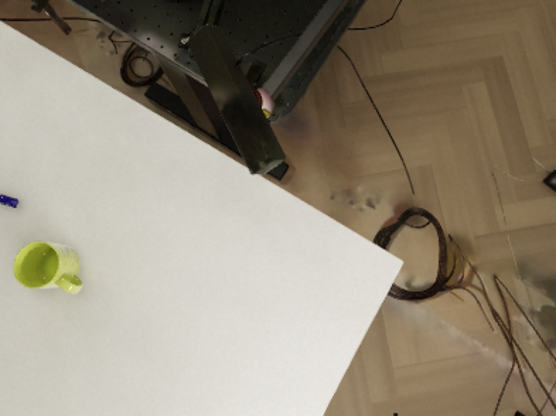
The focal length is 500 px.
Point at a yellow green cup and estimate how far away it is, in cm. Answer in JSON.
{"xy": [53, 272], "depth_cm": 100.8}
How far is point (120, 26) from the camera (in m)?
0.926
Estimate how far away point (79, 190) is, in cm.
105.6
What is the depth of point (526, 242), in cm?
174.8
